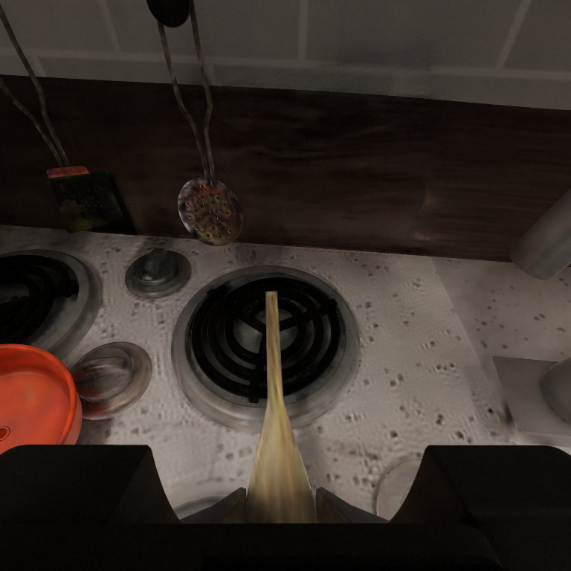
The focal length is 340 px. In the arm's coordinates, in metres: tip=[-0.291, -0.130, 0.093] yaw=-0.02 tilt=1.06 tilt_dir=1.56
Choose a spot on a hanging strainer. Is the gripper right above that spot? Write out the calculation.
Hanging strainer: at (234, 233)
Spot straight below the gripper: (278, 511)
Offset right in the picture ≈ -0.031 m
Offset up in the picture ≈ 0.149 m
Picture right, in the arm's axes = (cos(yaw), sin(yaw)) = (cos(-0.02), sin(-0.02)) = (1.000, -0.020)
Picture up, in the arm's axes = (-sin(yaw), cos(yaw)) = (0.020, 1.000)
Move = offset right * picture right + offset up * picture up = -0.031 * (1.000, -0.020) + 0.149 * (0.020, 1.000) = (-0.028, 0.150) m
New position = tip + move = (-0.291, -0.130) + (-0.028, 0.150) = (-0.319, 0.020) m
Distance to move = sqrt((-0.028)^2 + 0.150^2) = 0.153 m
Lined up (within 0.02 m)? 0.153 >= 0.02, so no
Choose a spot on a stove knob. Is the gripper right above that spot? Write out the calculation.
Stove knob: at (110, 362)
Spot straight below the gripper: (278, 511)
Offset right in the picture ≈ -0.107 m
Offset up in the picture ≈ 0.078 m
Picture right, in the arm's axes = (cos(yaw), sin(yaw)) = (cos(-0.02), sin(-0.02)) = (1.000, -0.020)
Picture up, in the arm's axes = (-sin(yaw), cos(yaw)) = (0.020, 1.000)
Move = offset right * picture right + offset up * picture up = -0.107 * (1.000, -0.020) + 0.078 * (0.020, 1.000) = (-0.105, 0.080) m
New position = tip + move = (-0.291, -0.130) + (-0.105, 0.080) = (-0.396, -0.050) m
Distance to move = sqrt((-0.105)^2 + 0.080^2) = 0.132 m
Lined up (within 0.02 m)? 0.132 >= 0.02, so no
